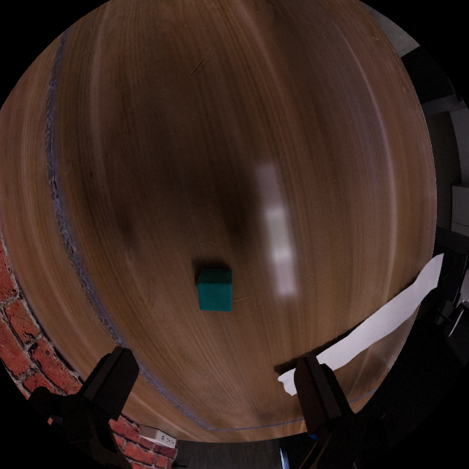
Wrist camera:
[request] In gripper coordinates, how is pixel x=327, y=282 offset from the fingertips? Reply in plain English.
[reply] Pixel x=327, y=282 is 104 mm to the right, 0 mm up and 85 mm forward.
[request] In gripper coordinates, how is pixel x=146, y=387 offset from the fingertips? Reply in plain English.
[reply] Pixel x=146, y=387 is 144 mm to the left, 229 mm down and 92 mm forward.
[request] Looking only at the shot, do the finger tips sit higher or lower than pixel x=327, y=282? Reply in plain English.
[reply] The finger tips are lower in the shot.
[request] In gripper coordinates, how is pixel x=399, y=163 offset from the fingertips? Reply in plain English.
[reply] Pixel x=399, y=163 is 188 mm to the right, 128 mm up and 80 mm forward.
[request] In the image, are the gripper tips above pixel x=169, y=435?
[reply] Yes.
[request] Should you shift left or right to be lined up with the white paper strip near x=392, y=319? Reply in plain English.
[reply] Confirmed: right.
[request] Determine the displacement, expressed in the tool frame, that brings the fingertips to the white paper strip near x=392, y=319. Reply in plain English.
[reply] In the end effector's own frame, reaching the white paper strip near x=392, y=319 takes a move of 244 mm to the right, 80 mm down and 84 mm forward.
